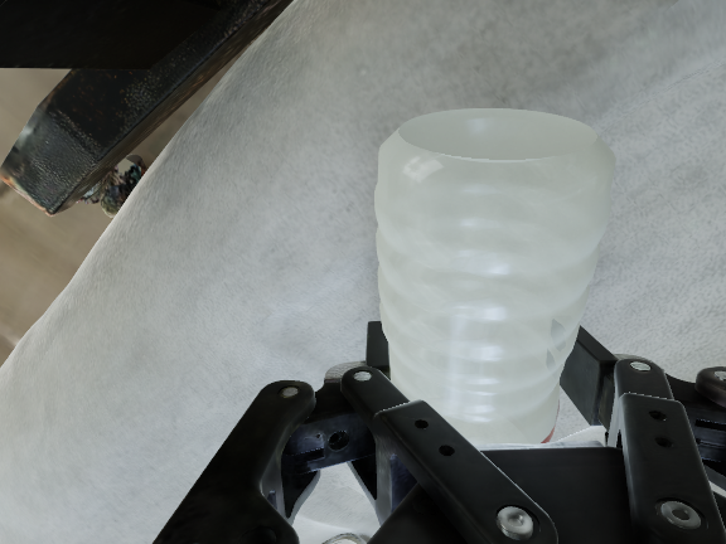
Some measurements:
The distance from the camera to the spot at pixel <628, 339> is 8.0 inches.
In this image, the spot at pixel <144, 344> is behind the spot at pixel <595, 324> by roughly 1.3 inches.
Relative to the camera, the spot at pixel <195, 472> sits at a depth of 9.7 inches.
In camera coordinates, the spot at pixel <185, 57> has a depth of 17.2 inches.
The depth of the spot at pixel <719, 174> is 6.3 inches.
